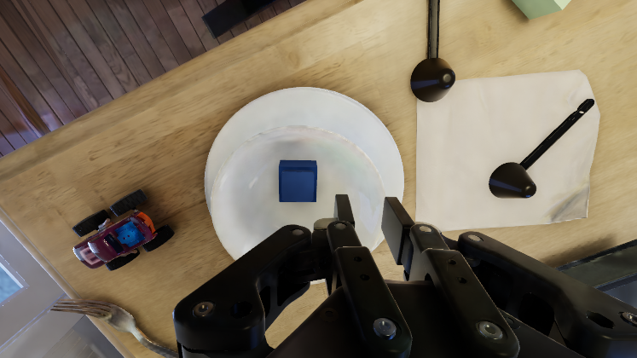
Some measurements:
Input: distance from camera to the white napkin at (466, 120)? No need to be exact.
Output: 26 centimetres.
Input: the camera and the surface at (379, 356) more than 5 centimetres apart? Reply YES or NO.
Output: YES.
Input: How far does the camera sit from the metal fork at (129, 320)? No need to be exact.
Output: 31 centimetres.
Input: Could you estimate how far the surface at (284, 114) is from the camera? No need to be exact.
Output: 24 centimetres.
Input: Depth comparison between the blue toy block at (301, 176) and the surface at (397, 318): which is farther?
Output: The blue toy block at (301, 176).
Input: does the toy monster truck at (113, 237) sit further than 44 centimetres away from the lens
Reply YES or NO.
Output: NO.
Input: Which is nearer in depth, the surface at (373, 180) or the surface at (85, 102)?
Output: The surface at (373, 180).
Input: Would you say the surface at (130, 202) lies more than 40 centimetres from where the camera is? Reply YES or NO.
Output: NO.
